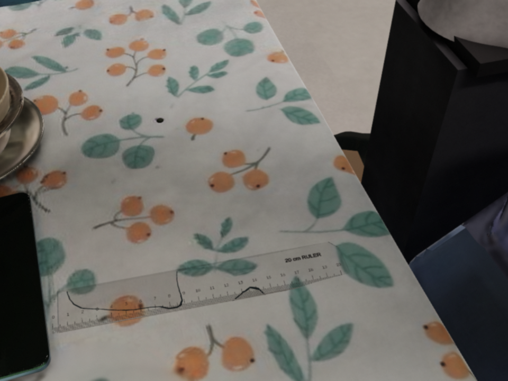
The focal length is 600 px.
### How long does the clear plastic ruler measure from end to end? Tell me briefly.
20.2cm, roughly.

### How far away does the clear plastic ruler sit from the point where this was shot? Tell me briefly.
41.2cm from the camera.

